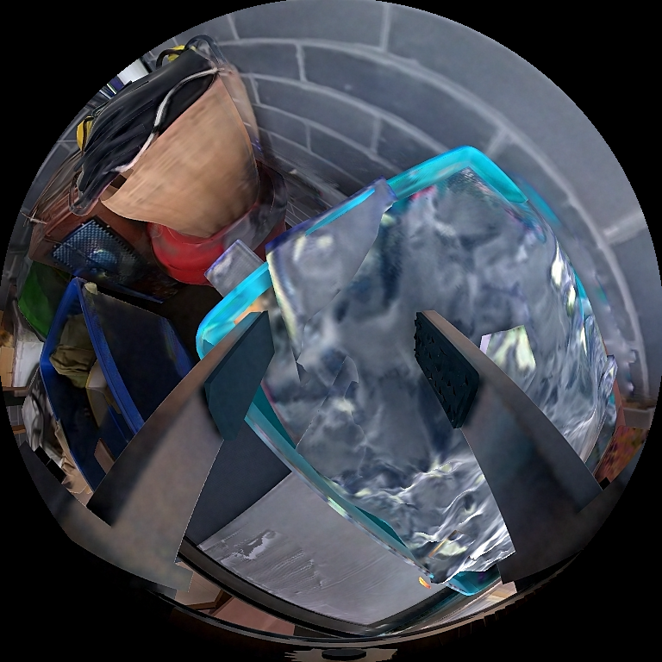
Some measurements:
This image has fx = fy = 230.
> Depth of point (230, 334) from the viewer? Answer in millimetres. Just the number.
73
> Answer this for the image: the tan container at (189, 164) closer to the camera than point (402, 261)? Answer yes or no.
no
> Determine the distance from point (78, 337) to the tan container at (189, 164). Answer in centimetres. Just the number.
69.2
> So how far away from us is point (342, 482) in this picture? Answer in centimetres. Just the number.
9.2
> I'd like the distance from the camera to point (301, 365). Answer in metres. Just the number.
0.099
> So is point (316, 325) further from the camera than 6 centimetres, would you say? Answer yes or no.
yes
